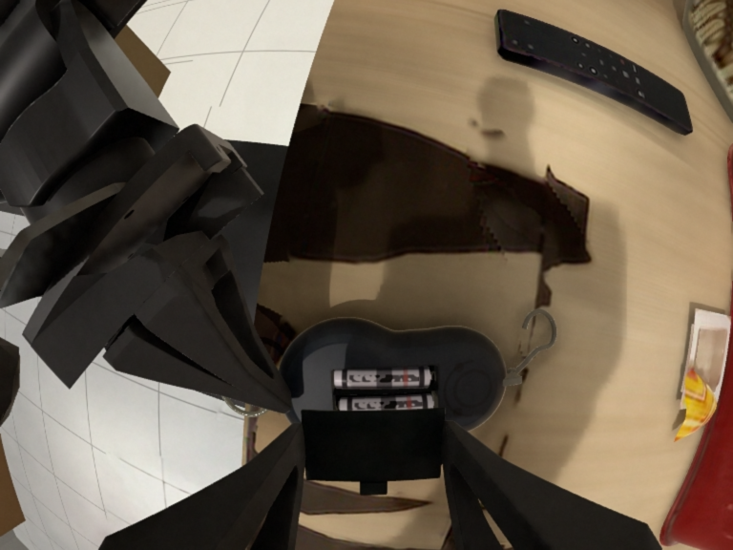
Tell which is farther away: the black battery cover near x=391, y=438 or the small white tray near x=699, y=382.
The small white tray.

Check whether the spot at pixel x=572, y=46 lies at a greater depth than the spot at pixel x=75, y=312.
Yes.

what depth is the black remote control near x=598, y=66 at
Approximately 152 mm.

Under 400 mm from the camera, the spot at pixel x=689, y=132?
Yes.

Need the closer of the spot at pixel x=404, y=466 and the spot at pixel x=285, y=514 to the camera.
The spot at pixel x=285, y=514.

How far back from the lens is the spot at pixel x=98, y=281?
Approximately 75 mm.

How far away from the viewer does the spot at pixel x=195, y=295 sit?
Approximately 82 mm.

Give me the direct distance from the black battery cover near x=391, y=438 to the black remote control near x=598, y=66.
Approximately 258 mm.

